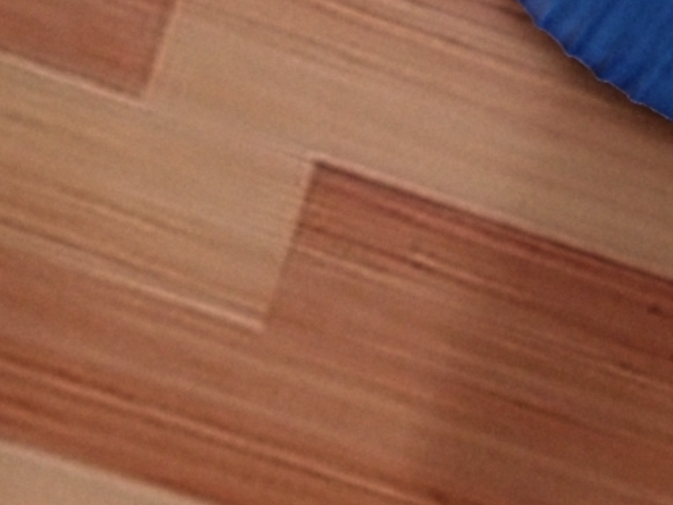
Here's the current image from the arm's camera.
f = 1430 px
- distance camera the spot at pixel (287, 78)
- Approx. 9.6 inches.
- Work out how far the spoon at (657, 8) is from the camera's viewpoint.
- Approx. 9.2 inches.
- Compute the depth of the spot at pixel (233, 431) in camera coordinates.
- Approx. 9.2 inches.
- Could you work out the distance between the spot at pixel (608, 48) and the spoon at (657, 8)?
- Approx. 0.4 inches.
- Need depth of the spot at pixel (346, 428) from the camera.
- Approx. 9.3 inches.
